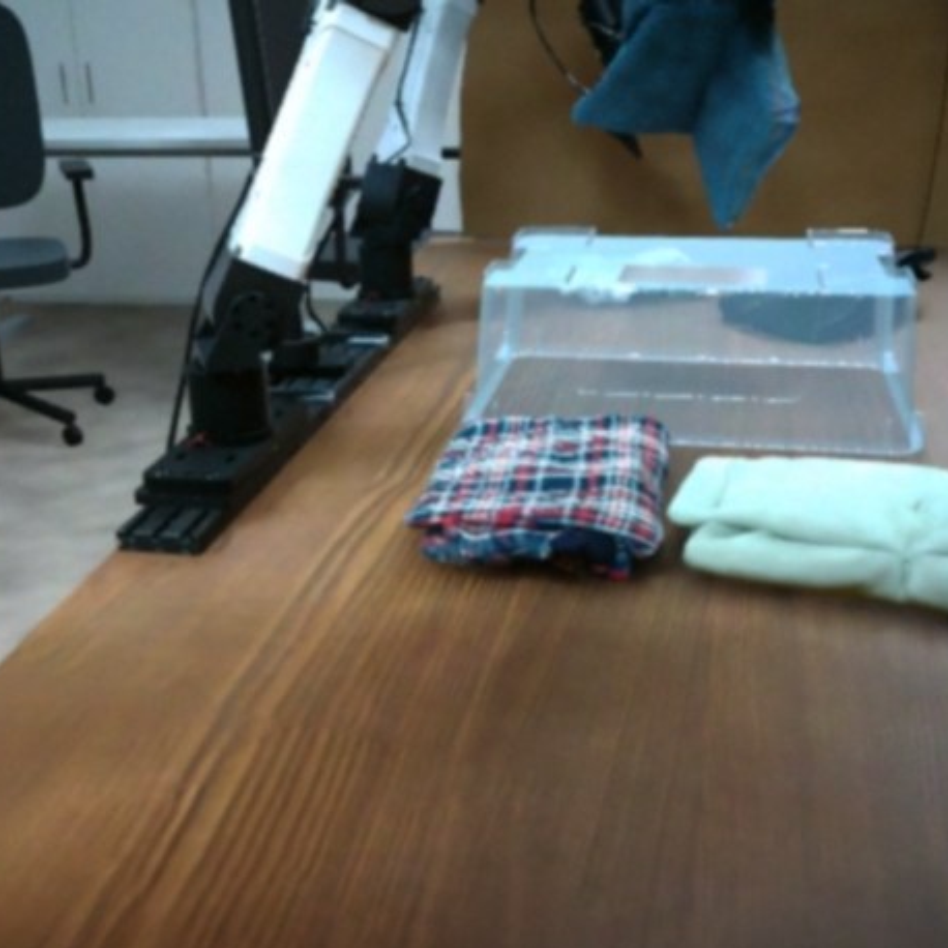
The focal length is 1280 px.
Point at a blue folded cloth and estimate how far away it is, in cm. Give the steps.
Position in the image: (715, 67)
Edges: (621, 34), (788, 141)
Size in the image = √((788 − 621)² + (141 − 34)²) = 198 px
Actual size ≈ 18.7 cm
Distance = focal length × actual size ÷ size in the image = 1280 × 18.7 ÷ 198 = 120.9 cm
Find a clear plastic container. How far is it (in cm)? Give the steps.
Position in the image: (572, 309)
Edges: (480, 324), (914, 344)
Size in the image = √((914 − 480)² + (344 − 324)²) = 434 px
Actual size ≈ 35.3 cm
Distance = focal length × actual size ÷ size in the image = 1280 × 35.3 ÷ 434 = 104.1 cm
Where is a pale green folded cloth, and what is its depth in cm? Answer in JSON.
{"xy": [876, 532], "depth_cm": 80.5}
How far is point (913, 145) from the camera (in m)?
1.806
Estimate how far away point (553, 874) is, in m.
0.563
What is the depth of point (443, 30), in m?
1.392
